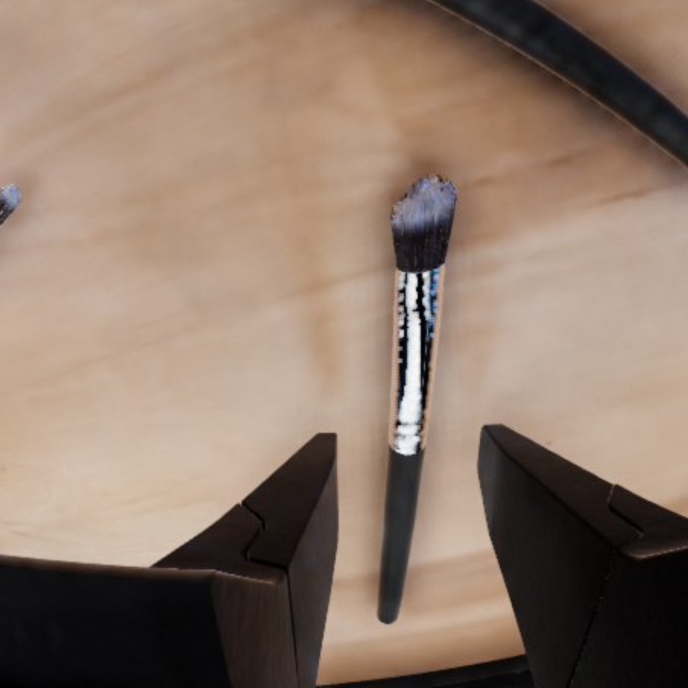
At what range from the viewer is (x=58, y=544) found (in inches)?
6.04

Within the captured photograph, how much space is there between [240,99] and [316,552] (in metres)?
0.065

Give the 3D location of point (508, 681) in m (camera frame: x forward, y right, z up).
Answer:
(0.203, 0.067, -0.134)

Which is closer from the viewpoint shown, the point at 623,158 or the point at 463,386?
the point at 623,158

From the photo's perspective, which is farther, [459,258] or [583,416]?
[583,416]

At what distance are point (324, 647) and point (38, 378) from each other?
0.475ft

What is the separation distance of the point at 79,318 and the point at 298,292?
0.137ft

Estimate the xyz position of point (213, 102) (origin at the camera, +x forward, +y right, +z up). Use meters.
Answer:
(0.079, -0.018, 0.035)

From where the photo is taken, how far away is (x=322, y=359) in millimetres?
109

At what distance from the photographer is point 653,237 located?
92mm

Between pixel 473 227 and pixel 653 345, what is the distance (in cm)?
4.8

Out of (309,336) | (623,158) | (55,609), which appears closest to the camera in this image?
(55,609)

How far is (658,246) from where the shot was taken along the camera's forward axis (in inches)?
3.66

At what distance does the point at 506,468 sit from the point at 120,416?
0.079m

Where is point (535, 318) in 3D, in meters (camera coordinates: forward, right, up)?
(0.103, 0.035, 0.005)

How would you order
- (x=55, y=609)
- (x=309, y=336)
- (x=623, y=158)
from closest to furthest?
(x=55, y=609), (x=623, y=158), (x=309, y=336)

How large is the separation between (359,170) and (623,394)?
7.4 centimetres

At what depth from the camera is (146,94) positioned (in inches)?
3.04

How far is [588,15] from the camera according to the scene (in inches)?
2.74

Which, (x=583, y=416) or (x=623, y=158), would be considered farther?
(x=583, y=416)

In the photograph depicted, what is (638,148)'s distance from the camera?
0.269ft

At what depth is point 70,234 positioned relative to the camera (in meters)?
0.091

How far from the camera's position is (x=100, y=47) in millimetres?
72
